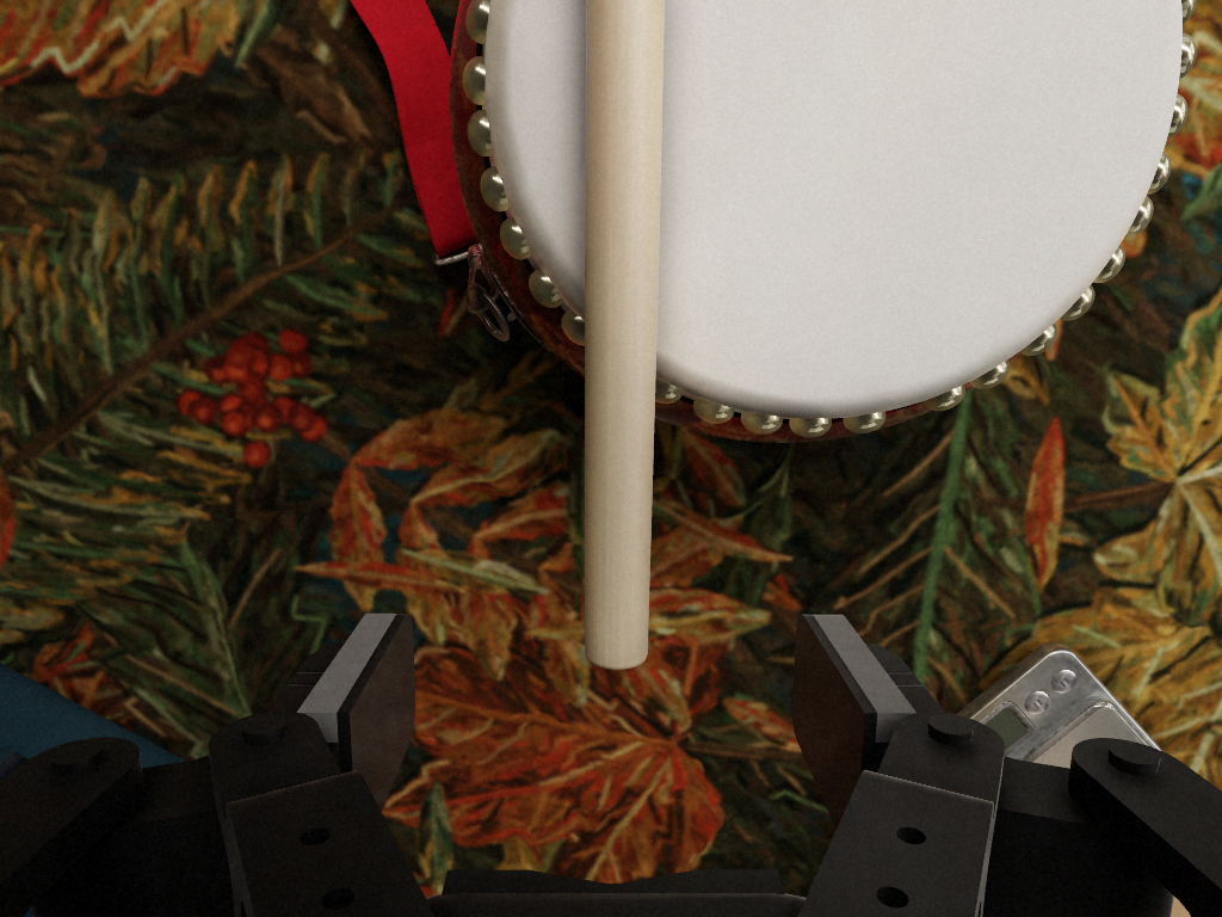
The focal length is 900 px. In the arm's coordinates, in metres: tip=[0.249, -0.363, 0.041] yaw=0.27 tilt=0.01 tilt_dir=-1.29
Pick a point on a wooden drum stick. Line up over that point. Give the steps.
Wooden drum stick: at (621, 166)
Spot straight below the gripper: (602, 562)
Offset right in the picture ≈ 0.003 m
Offset up in the picture ≈ 0.086 m
Picture right, in the arm's axes = (cos(yaw), sin(yaw)) = (cos(0.27), sin(0.27)) = (0.964, 0.267)
Picture up, in the arm's axes = (-sin(yaw), cos(yaw)) = (-0.267, 0.964)
Move = offset right × picture right + offset up × picture up = 0.003 × (0.964, 0.267) + 0.086 × (-0.267, 0.964) = (-0.020, 0.084) m
Goal = tip + move = (0.249, -0.363) + (-0.020, 0.084) = (0.229, -0.279) m
Distance to move = √((-0.020)² + 0.084²) = 0.086 m
Lined up before the move (within 0.02 m)? 0.086 ≥ 0.02, so no
